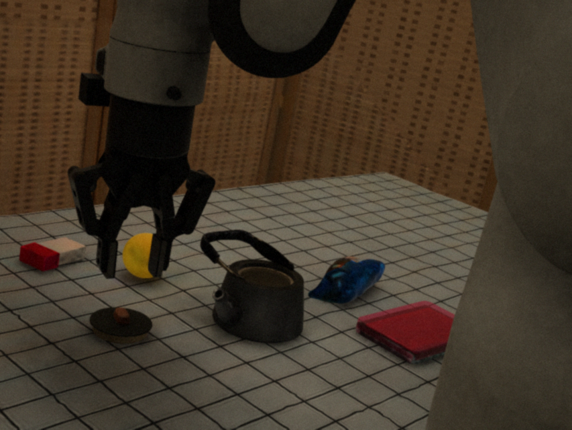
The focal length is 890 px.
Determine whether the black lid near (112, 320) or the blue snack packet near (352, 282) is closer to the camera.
the black lid
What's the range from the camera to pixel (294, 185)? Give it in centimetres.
approx. 145.3 centimetres
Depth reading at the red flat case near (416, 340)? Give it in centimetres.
approx. 92.4 centimetres
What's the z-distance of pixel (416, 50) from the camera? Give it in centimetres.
approx. 175.0 centimetres
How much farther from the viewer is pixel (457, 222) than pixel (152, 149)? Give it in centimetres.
approx. 66.5 centimetres
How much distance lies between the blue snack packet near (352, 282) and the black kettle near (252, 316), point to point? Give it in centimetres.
approx. 17.1 centimetres
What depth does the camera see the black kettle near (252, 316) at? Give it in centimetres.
approx. 88.2 centimetres
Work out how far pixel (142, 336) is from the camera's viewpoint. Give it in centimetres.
approx. 84.4 centimetres
